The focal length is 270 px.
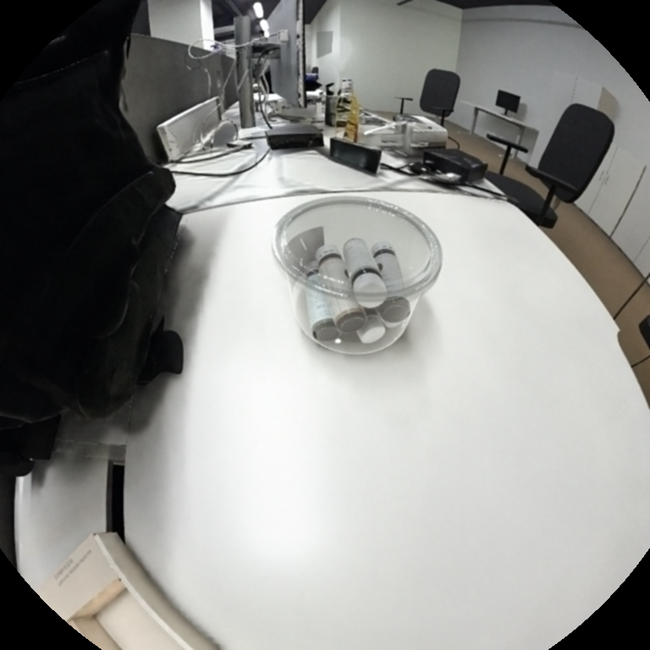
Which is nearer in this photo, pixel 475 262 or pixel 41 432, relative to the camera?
pixel 41 432

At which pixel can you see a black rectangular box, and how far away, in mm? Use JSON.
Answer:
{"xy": [440, 164], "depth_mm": 440}

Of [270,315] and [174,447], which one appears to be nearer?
[174,447]

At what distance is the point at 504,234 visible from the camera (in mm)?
337

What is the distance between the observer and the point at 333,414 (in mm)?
185

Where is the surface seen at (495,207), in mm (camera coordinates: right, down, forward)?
(308, -211, 391)

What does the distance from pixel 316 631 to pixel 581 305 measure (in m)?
0.446

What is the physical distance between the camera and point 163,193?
0.241m

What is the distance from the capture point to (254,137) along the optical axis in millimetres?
628

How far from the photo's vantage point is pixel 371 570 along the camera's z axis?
117 mm

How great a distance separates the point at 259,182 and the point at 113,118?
286mm

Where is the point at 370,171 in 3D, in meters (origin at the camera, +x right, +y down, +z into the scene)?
(0.083, -0.283, 0.442)

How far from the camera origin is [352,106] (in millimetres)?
471

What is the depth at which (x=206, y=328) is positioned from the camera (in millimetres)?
230

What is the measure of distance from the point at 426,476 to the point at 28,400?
0.279m

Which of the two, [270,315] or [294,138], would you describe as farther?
[294,138]

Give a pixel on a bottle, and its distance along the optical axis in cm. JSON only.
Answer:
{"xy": [345, 115], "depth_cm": 49.0}

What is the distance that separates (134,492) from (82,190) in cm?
23.0

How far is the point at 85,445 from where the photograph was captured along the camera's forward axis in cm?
15.4
